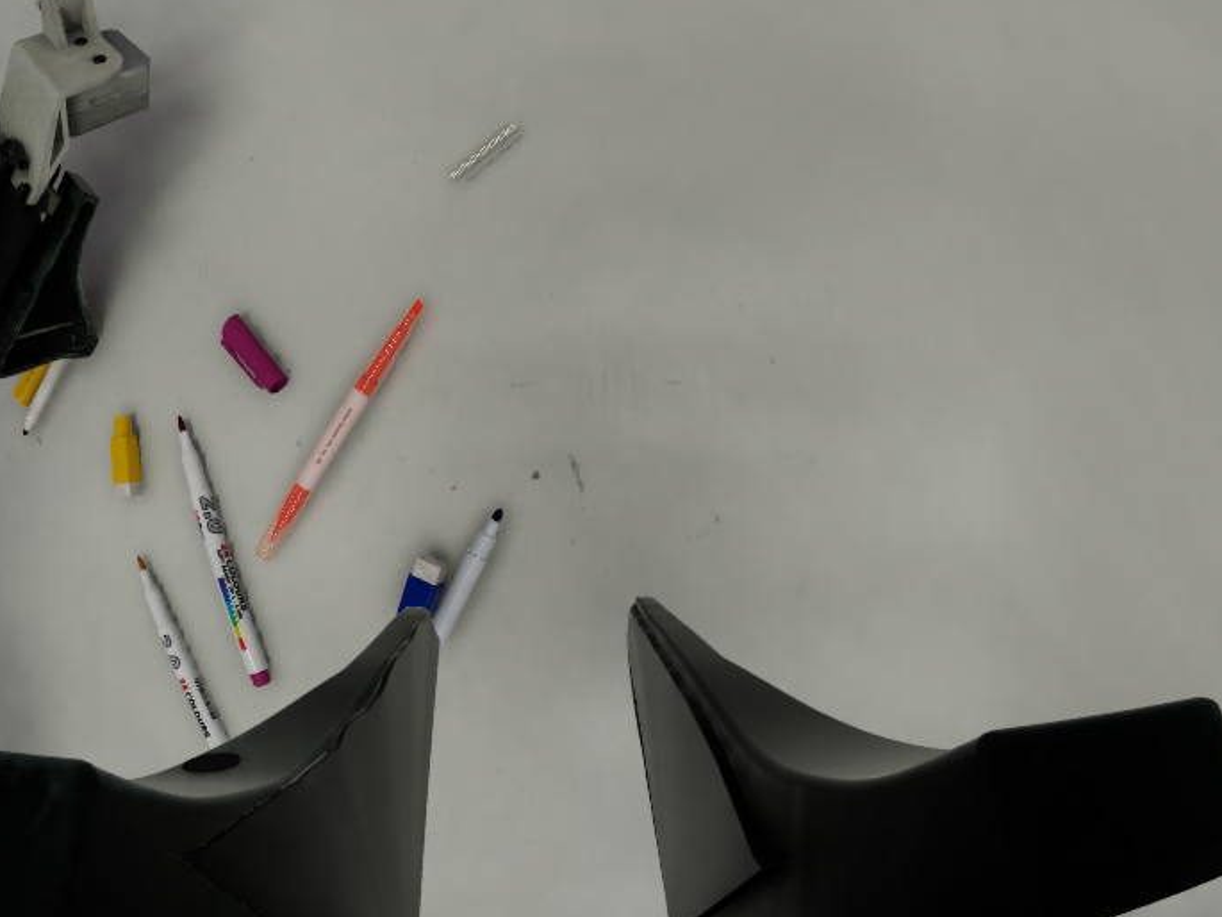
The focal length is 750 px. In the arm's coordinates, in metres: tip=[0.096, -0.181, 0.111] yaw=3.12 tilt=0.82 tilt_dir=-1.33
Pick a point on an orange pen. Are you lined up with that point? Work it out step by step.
Orange pen: at (350, 414)
Going straight down, the gripper lands at: (639, 516)
Offset right in the image ≈ -0.118 m
Offset up in the image ≈ 0.046 m
Image right, in the arm's axes = (cos(yaw), sin(yaw)) = (cos(3.12), sin(3.12)) = (-1.000, 0.022)
Image up, in the arm's axes = (-sin(yaw), cos(yaw)) = (-0.022, -1.000)
Move = offset right × image right + offset up × image up = -0.118 × (-1.000, 0.022) + 0.046 × (-0.022, -1.000) = (0.117, -0.049) m
Goal = tip + move = (0.096, -0.181) + (0.117, -0.049) = (0.213, -0.230) m
Length of the move = √(0.117² + (-0.049)²) = 0.127 m
Lined up (within 0.02 m)? 0.127 ≥ 0.02, so no
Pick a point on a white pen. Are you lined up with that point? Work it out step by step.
White pen: at (218, 543)
Going straight down, the gripper lands at: (639, 516)
Offset right in the image ≈ -0.196 m
Offset up in the image ≈ -0.007 m
Image right, in the arm's axes = (cos(yaw), sin(yaw)) = (cos(3.12), sin(3.12)) = (-1.000, 0.022)
Image up, in the arm's axes = (-sin(yaw), cos(yaw)) = (-0.022, -1.000)
Move = offset right × image right + offset up × image up = -0.196 × (-1.000, 0.022) + (-0.007) × (-0.022, -1.000) = (0.196, 0.003) m
Goal = tip + move = (0.096, -0.181) + (0.196, 0.003) = (0.292, -0.178) m
Length of the move = √(0.196² + 0.003²) = 0.196 m
Lined up (within 0.02 m)? 0.196 ≥ 0.02, so no
